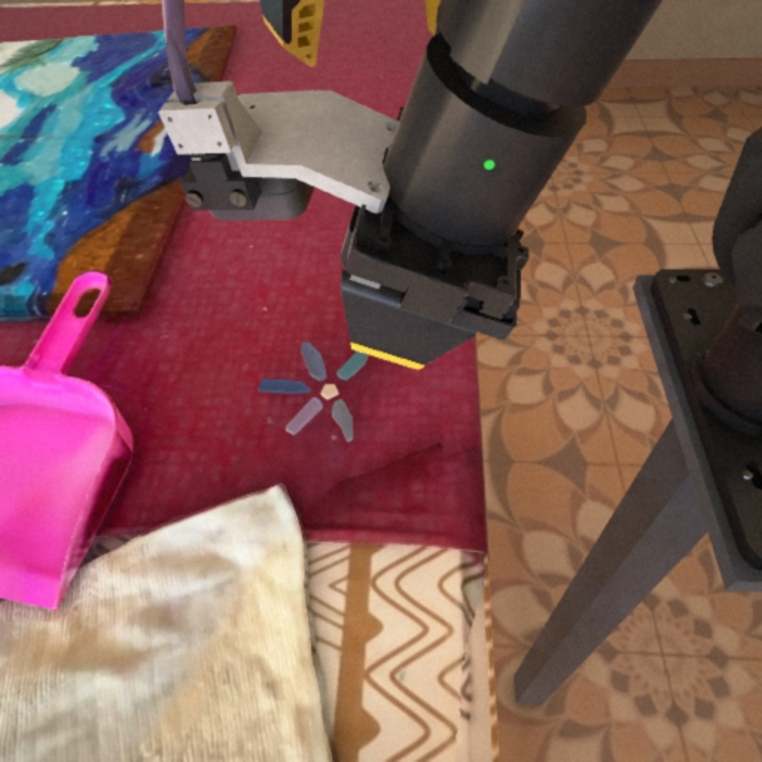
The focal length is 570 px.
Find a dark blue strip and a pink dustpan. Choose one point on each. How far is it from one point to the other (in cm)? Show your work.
Dark blue strip: pixel (265, 384), depth ≈ 34.8 cm
Pink dustpan: pixel (40, 475), depth ≈ 31.5 cm
Offset across the image ≈ 12.8 cm
Depth offset = 34.8 - 31.5 = 3.3 cm
Distance = √(offset across the image² + depth offset²) = √(12.8² + 3.3²) = 13.2 cm
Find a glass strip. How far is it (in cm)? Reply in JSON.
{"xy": [310, 356], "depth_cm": 35.9}
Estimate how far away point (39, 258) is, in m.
0.429
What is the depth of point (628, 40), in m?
0.154
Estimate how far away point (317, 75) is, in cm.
62.2
